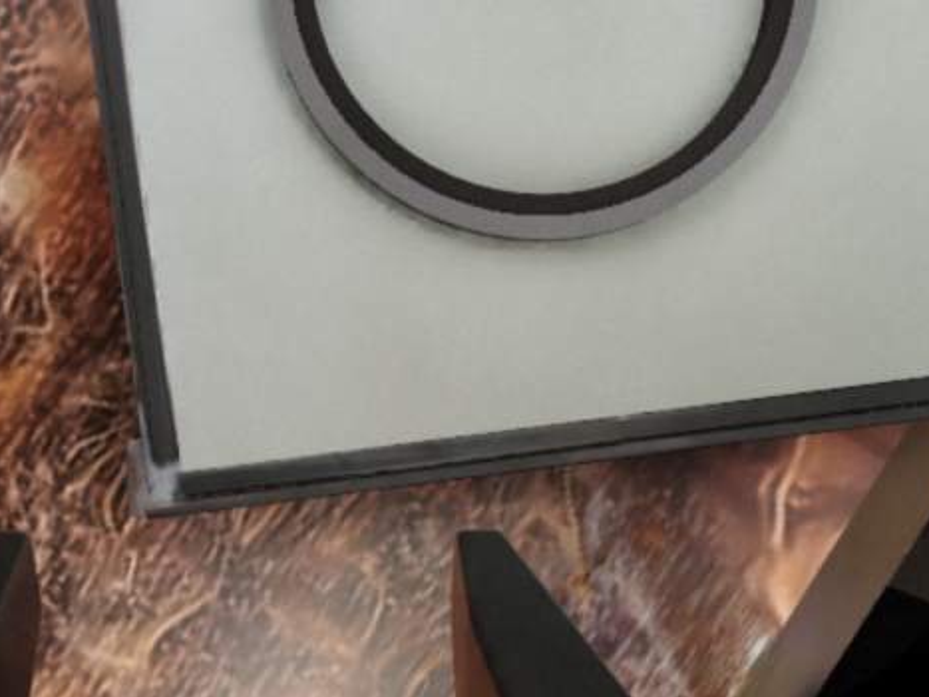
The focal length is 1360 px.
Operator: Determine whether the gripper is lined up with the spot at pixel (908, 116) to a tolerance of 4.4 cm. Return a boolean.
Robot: false
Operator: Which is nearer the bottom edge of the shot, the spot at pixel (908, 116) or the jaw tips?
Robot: the jaw tips
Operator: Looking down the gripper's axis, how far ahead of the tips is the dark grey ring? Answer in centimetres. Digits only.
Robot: 10.6
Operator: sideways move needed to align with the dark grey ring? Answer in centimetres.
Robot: right: 2.5
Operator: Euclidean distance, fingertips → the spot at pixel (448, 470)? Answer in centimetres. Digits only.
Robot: 10.3
